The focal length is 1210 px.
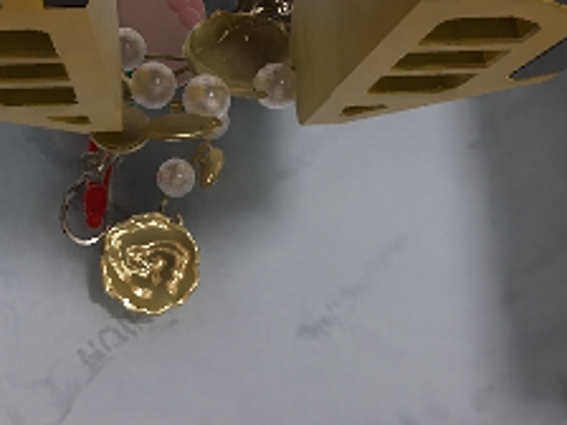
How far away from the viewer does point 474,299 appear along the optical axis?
0.20 meters

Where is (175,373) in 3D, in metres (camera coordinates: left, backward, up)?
(0.017, -0.194, -0.025)

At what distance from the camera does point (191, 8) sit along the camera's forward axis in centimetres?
19.8

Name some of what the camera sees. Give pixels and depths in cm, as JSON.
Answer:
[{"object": "gold flower pearl earring", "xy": [231, 69], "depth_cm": 16.9}]

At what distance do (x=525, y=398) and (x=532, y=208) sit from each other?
0.03 metres

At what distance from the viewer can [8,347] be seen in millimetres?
192

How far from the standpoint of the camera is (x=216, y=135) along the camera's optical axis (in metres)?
0.20

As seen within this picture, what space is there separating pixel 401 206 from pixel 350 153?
0.042 feet

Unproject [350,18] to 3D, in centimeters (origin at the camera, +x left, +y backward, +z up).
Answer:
(-0.7, -13.2, 2.1)

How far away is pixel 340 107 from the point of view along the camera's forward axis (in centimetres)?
15.1

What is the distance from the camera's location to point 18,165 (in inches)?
8.00

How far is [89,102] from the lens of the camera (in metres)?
0.14

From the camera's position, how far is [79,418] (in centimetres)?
19.0
